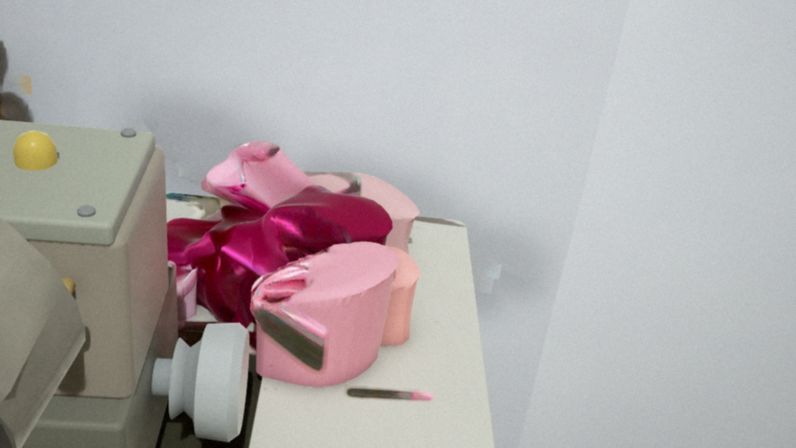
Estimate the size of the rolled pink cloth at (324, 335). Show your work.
True size ≈ 10.2 cm
Edges: (324, 249), (324, 386)
Size in the image = 386 − 249 = 137 px
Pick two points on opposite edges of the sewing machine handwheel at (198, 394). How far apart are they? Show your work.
True size ≈ 6.1 cm
Edges: (195, 431), (204, 331)
Size in the image = √((204 − 195)² + (431 − 331)²) = 100 px
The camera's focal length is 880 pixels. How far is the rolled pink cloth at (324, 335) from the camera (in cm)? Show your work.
Depth = focal length × true size / size in the image = 880 × 10.2 / 137 = 65.5 cm
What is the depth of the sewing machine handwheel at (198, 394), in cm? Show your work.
Depth = focal length × true size / size in the image = 880 × 6.1 / 100 = 53.7 cm
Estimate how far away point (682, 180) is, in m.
0.955
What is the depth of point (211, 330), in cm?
55.3
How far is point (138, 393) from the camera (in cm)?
51.5
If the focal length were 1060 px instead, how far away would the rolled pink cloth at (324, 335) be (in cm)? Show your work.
Depth = focal length × true size / size in the image = 1060 × 10.2 / 137 = 78.9 cm
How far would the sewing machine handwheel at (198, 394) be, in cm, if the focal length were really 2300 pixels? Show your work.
Depth = focal length × true size / size in the image = 2300 × 6.1 / 100 = 140.3 cm
